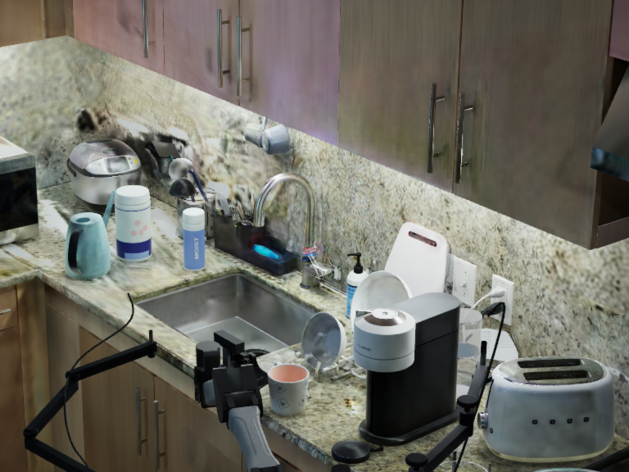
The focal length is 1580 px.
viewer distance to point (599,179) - 3.19m
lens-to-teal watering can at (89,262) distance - 4.48m
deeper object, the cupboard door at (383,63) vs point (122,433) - Point (122,433)
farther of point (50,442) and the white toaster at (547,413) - Point (50,442)
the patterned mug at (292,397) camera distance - 3.76m
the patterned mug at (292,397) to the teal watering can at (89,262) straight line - 0.98m
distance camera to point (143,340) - 4.17m
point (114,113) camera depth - 5.21m
